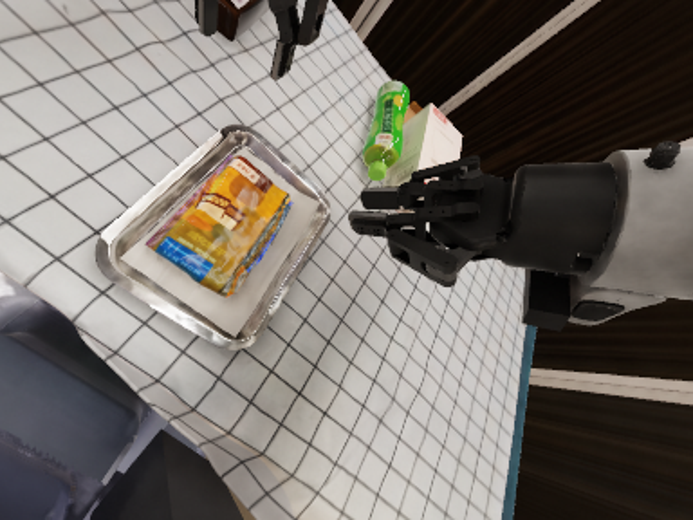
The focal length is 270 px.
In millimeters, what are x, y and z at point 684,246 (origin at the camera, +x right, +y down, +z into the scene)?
(166, -7, 156)

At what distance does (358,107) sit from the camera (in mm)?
538

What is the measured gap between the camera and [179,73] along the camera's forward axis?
33.1 cm

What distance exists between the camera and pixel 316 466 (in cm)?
32.7

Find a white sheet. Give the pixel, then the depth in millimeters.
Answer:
[239, 311], 297 millimeters

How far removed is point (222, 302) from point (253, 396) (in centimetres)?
11.3

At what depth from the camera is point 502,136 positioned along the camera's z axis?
1.00 m

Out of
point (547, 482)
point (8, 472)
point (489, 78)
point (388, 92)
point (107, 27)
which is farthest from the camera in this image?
point (489, 78)

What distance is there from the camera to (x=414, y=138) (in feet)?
1.72

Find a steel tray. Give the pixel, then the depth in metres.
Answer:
(157, 206), 0.270 metres

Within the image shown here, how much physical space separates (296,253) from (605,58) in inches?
40.10

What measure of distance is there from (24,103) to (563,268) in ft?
1.58

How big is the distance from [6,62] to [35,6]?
80mm

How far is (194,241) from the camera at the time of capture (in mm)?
272

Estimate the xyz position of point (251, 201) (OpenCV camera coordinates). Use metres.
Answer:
(-0.123, -0.072, 0.323)

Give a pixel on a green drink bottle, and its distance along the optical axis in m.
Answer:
(390,125), 0.485 m

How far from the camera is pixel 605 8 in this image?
81.7 centimetres

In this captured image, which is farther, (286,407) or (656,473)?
(656,473)

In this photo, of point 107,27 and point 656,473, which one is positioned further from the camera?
point 656,473

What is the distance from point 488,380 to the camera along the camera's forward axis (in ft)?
1.92
